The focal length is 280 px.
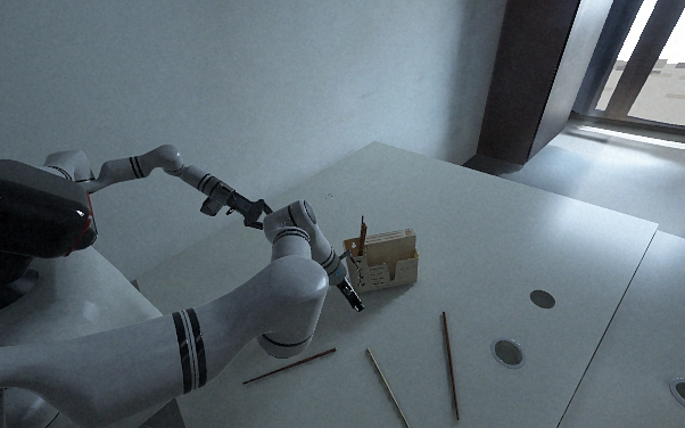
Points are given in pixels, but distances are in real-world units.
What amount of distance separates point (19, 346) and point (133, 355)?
0.234 feet

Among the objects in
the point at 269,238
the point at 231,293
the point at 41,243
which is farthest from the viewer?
the point at 269,238

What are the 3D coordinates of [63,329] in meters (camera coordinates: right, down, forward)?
(-0.298, 0.122, 0.282)

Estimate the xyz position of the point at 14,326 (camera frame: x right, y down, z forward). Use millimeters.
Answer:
(-351, 119, 282)

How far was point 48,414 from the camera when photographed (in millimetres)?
229

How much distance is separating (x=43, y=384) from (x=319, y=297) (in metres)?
0.200

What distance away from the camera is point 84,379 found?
0.603ft

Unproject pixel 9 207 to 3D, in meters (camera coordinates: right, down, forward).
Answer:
(-0.330, -0.006, 0.263)

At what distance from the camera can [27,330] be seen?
0.273m

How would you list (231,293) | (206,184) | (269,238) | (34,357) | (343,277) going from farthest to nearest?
(206,184) > (343,277) > (269,238) > (231,293) > (34,357)

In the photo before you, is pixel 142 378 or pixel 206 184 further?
pixel 206 184

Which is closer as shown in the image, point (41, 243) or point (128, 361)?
point (128, 361)

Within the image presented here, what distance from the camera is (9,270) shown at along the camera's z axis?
301 millimetres

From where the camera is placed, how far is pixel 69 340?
0.656 feet

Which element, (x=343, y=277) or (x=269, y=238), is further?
(x=343, y=277)

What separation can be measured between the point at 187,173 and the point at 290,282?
2.084 feet

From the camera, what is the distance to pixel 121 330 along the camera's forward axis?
0.710ft

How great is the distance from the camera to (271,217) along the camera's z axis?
473 mm

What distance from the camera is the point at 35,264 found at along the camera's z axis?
0.358 metres

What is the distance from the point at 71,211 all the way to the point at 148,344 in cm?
20.5

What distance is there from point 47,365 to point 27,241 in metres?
0.182

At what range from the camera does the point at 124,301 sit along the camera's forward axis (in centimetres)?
39.7

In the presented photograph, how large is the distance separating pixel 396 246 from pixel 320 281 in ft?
1.787
